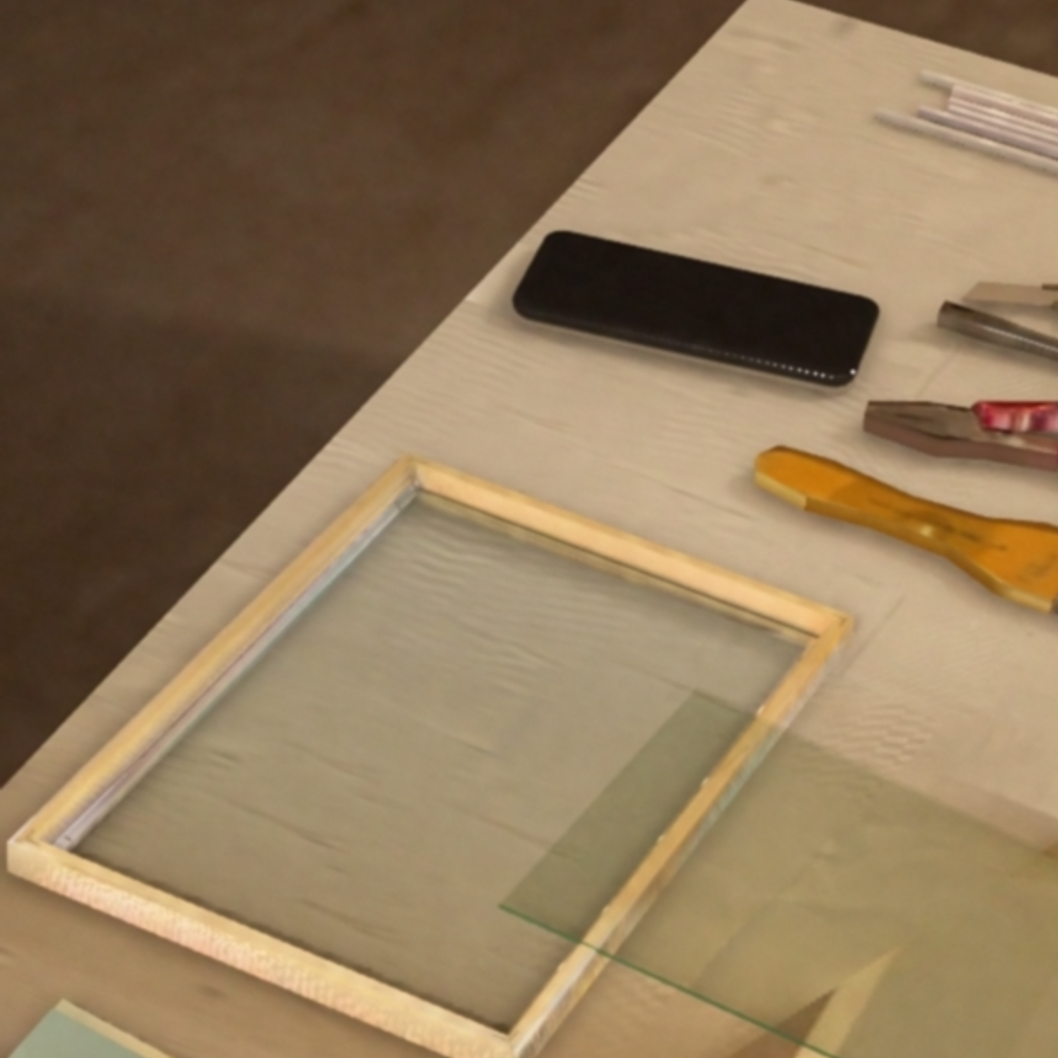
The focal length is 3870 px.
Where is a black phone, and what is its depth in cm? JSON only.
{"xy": [654, 315], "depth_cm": 184.6}
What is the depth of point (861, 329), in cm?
185.5
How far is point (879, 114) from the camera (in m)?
2.045
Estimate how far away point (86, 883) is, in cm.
146.7
